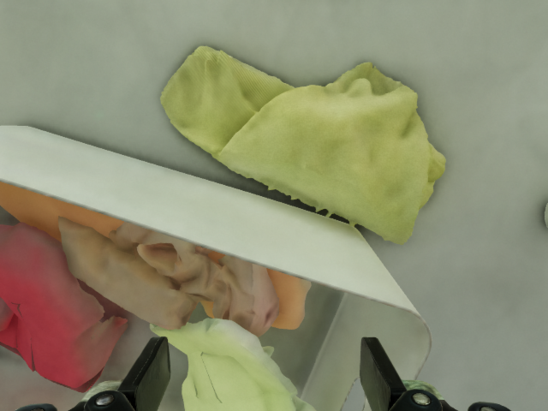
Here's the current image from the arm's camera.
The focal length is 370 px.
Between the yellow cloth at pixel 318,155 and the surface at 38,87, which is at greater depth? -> Of the yellow cloth at pixel 318,155 and the surface at 38,87, the camera is farther from the surface at 38,87.
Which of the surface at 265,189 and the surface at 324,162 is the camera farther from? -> Of the surface at 265,189 and the surface at 324,162, the one farther from the camera is the surface at 265,189.
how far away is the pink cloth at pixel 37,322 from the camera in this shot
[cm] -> In camera coordinates, the pink cloth at pixel 37,322 has a depth of 32.2 cm.
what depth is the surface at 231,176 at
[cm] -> The distance between the lens and the surface at 231,176 is 35.8 cm.
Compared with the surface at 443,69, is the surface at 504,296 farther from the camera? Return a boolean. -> true
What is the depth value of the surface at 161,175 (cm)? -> In this image, the depth of the surface at 161,175 is roughly 31.5 cm.
